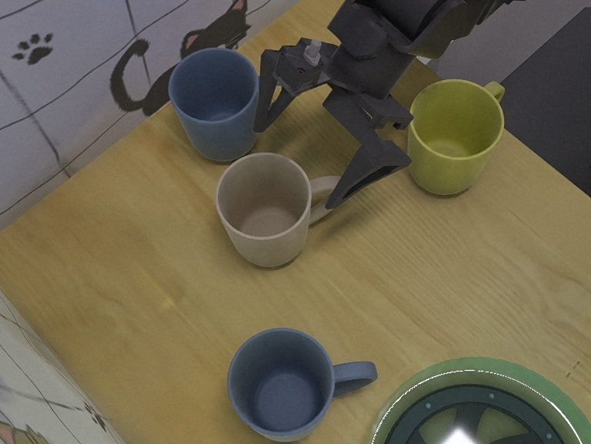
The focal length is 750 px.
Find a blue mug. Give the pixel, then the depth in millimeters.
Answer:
[208, 108], 824 millimeters

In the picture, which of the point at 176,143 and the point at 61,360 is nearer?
the point at 61,360

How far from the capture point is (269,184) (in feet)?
2.448

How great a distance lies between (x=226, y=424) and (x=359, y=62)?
35.2 cm

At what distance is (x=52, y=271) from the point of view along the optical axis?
769 mm

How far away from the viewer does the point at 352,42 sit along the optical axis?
1.933ft

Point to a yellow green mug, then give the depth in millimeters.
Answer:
[437,127], 789 millimeters

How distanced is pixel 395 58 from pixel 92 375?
16.19 inches

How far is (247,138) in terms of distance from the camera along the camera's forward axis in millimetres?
771

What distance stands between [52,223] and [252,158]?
0.793 ft

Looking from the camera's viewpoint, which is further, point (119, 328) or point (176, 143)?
point (176, 143)

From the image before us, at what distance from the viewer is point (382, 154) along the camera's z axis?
586 millimetres

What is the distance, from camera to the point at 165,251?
0.773m

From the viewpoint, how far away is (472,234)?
2.518ft

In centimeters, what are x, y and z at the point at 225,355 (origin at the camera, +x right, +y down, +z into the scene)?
(-6.7, 12.9, 72.7)

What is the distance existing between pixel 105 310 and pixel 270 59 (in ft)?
0.998

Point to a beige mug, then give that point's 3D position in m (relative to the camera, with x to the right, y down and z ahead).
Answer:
(269, 223), at (-0.027, 0.001, 0.777)

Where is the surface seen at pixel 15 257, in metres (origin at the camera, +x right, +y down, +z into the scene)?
(-0.290, 0.036, 0.777)

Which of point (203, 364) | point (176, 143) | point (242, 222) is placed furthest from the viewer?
point (176, 143)

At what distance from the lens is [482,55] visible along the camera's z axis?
5.755ft
